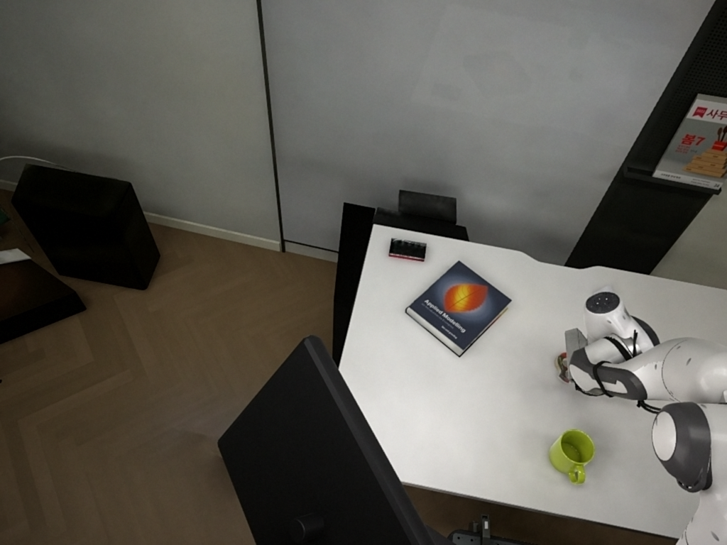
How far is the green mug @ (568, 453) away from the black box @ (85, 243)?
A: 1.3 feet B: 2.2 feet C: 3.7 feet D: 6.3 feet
D: 6.3 feet
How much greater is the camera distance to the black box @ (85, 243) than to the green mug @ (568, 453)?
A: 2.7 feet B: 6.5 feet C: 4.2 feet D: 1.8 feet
A: 2.7 feet
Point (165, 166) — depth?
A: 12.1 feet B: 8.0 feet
B: 8.0 feet
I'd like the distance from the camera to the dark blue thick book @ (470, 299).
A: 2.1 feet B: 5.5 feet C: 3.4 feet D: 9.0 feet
B: 5.5 feet
